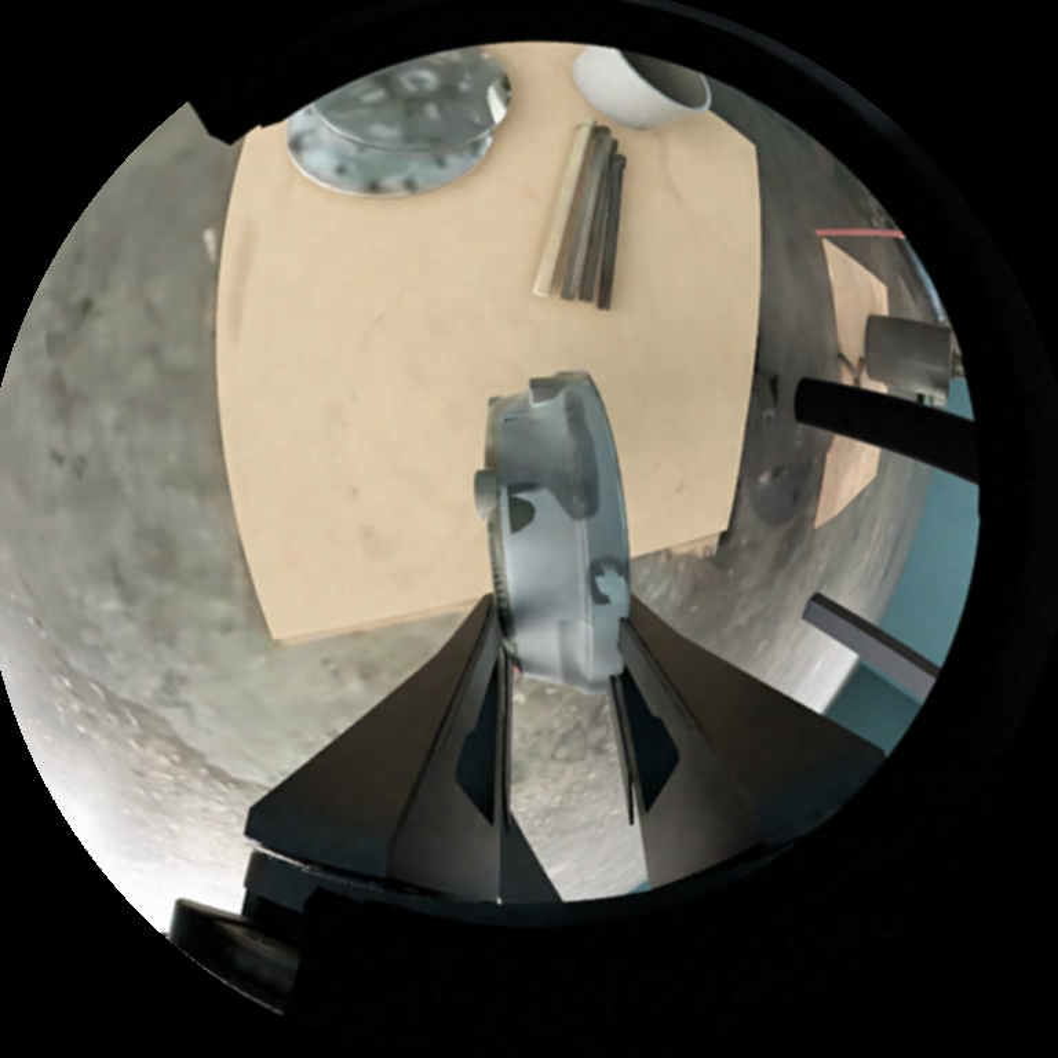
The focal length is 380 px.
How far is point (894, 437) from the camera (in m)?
0.21
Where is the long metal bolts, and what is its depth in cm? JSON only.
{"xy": [597, 185], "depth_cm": 13.6}
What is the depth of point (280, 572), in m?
0.15
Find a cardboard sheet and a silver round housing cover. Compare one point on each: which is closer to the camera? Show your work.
Cardboard sheet: pixel (850, 313), depth ≈ 30.7 cm
Silver round housing cover: pixel (555, 528), depth ≈ 7.9 cm
Depths: 7.9 < 30.7
Closer: silver round housing cover
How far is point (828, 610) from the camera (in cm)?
48.6
